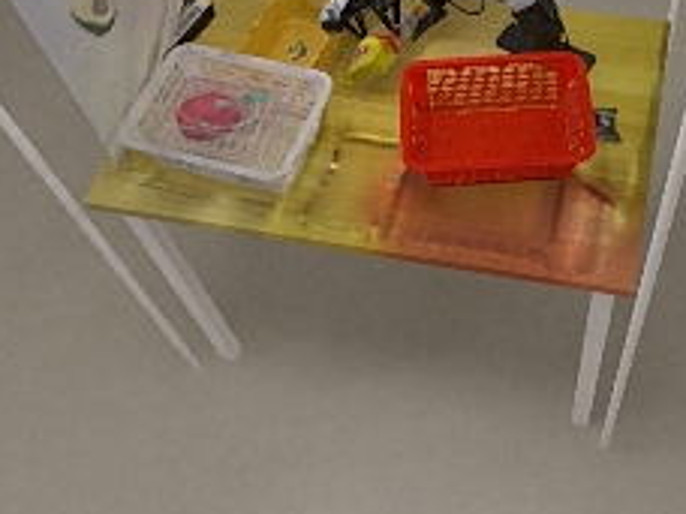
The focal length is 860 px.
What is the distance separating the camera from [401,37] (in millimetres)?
1649

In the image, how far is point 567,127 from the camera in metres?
1.551

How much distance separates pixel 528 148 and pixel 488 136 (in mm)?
78

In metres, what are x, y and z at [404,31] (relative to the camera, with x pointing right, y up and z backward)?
(0.118, 0.434, -1.653)

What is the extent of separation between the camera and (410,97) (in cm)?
154.3

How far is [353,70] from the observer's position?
5.432ft

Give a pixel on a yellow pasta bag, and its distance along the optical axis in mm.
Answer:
(374, 52), 1612 mm

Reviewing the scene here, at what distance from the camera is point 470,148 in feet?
5.157

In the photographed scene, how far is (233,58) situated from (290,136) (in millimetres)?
175

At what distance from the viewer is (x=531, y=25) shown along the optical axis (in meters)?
1.567

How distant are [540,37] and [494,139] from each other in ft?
0.708

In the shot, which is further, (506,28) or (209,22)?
(209,22)

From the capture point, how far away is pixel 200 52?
1678mm

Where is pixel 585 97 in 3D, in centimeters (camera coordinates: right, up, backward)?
(42.3, 28.3, -147.0)

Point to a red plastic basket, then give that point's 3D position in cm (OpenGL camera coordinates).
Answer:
(503, 151), at (29.4, 19.5, -155.6)

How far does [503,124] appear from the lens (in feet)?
5.213

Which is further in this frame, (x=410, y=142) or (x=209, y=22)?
(x=209, y=22)

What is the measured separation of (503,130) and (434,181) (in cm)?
17.1

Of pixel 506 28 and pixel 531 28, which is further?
pixel 506 28
